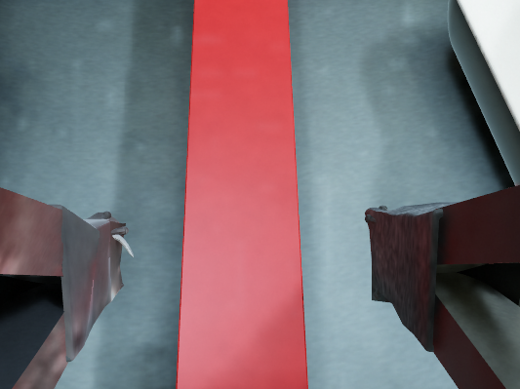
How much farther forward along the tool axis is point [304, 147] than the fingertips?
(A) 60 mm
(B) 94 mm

(A) 60 mm

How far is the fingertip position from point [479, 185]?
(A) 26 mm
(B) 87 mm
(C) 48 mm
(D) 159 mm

(B) 87 mm

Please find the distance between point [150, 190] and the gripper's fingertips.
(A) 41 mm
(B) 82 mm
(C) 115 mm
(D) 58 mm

(D) 58 mm

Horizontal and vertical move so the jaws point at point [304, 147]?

18 mm to the right, then 13 mm up

